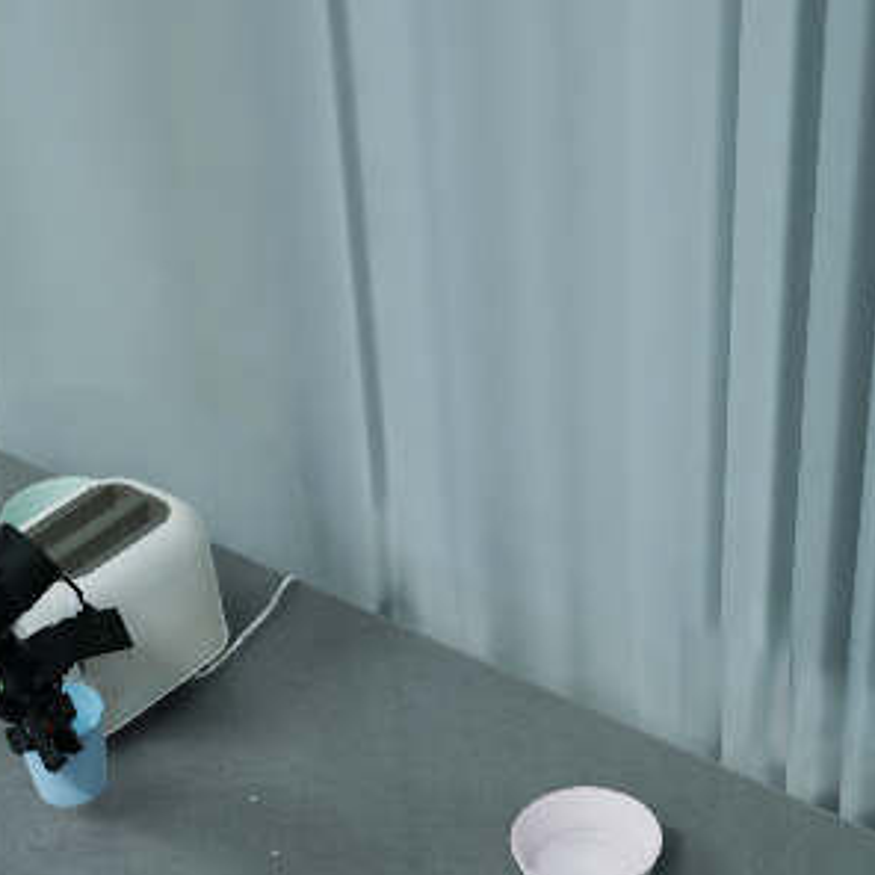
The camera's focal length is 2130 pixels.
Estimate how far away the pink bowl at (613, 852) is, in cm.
174.8
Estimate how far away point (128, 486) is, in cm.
196.7
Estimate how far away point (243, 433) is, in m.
2.121
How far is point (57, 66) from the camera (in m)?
1.986
